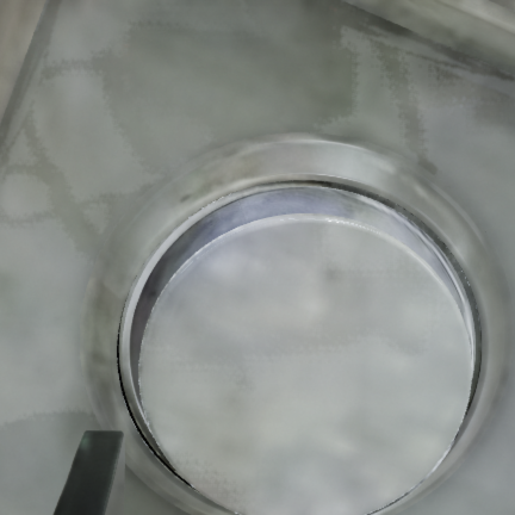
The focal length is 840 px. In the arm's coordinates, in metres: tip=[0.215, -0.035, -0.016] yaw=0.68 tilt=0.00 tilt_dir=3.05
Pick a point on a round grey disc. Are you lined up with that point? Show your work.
Round grey disc: pixel (274, 411)
Spot straight below the gripper: (318, 382)
Offset right in the image: about -0.011 m
Offset up in the image: about -0.008 m
Image right, in the arm's axes = (cos(yaw), sin(yaw)) = (cos(0.68), sin(0.68)) = (0.778, 0.629)
Image up, in the arm's axes = (-sin(yaw), cos(yaw)) = (-0.629, 0.778)
Move = offset right * image right + offset up * image up = -0.011 * (0.778, 0.629) + (-0.008) * (-0.629, 0.778) = (-0.004, -0.013) m
Target = tip + move = (0.215, -0.035) + (-0.004, -0.013) = (0.211, -0.048) m
Length of the move = sqrt((-0.004)^2 + (-0.013)^2) = 0.014 m
Lined up (within 0.02 m)? 0.014 < 0.02, so yes
